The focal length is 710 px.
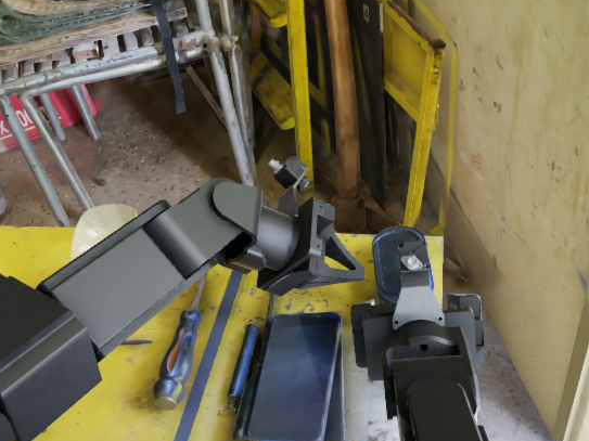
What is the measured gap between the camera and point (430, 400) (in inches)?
20.03

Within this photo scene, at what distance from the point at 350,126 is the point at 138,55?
420 millimetres

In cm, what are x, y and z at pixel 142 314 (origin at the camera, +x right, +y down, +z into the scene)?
(-12.4, 7.7, 57.5)

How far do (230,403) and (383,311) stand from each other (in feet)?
0.599

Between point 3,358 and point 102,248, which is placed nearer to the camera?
point 3,358

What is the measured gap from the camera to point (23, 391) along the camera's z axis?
0.490 meters

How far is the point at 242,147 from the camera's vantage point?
146.5cm

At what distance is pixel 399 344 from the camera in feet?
2.001

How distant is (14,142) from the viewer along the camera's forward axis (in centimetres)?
189.0

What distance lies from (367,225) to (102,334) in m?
1.011

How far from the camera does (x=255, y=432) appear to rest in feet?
2.164

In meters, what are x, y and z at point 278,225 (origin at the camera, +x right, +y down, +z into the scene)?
(-0.016, 0.005, 0.688)

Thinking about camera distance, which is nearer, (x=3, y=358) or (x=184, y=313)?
(x=3, y=358)

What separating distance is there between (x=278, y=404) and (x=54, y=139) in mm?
920

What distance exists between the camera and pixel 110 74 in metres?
1.317

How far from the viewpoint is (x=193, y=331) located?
0.766m

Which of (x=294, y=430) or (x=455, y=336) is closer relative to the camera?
(x=455, y=336)
